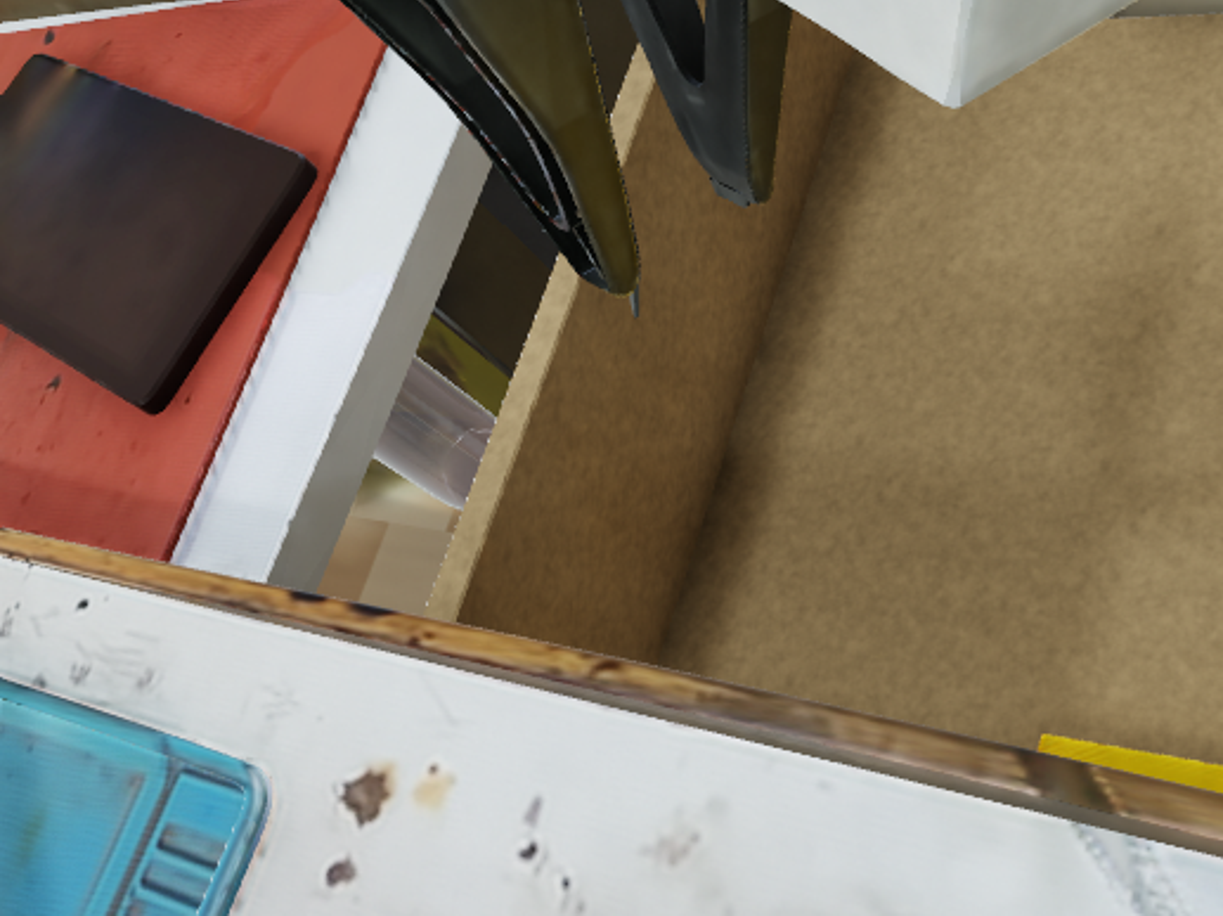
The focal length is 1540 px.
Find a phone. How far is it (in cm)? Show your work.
Position in the image: (188, 233)
Edges: (31, 342), (179, 104)
Size in pixels = sqrt((179 - 31)^2 + (342 - 104)^2) = 280 px
Actual size ≈ 7.9 cm
Distance from the camera = focal length * actual size / size in pixels = 1540 * 7.9 / 280 = 43.5 cm
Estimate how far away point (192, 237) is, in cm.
40.4
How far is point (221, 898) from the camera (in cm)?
24.7
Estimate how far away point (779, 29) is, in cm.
21.4
